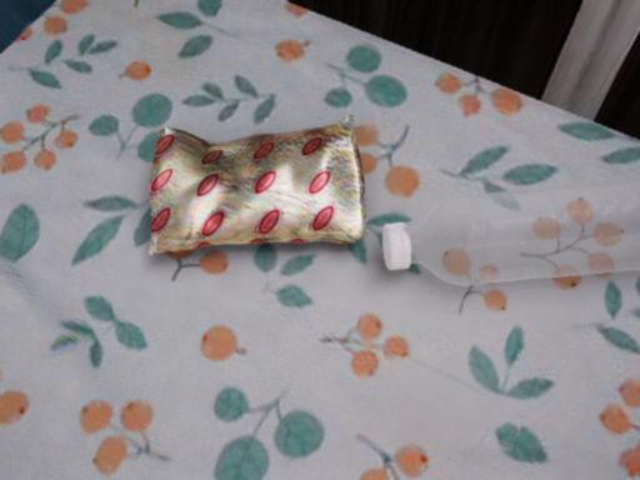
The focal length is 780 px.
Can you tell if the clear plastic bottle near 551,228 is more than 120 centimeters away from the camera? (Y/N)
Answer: N
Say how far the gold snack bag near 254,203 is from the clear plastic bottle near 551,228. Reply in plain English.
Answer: Close to 19.9 centimeters.
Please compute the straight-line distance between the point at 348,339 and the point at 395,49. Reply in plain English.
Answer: ~27.6 centimeters
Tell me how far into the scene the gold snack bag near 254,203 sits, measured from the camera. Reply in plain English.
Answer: Estimated at 53.5 centimeters.
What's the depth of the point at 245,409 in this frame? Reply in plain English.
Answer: 49.8 centimeters or so.
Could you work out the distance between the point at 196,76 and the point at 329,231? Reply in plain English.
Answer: Estimated: 19.8 centimeters.
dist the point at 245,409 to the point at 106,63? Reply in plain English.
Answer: About 32.4 centimeters, straight-line.
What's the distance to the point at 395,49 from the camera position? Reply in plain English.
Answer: Roughly 67.2 centimeters.
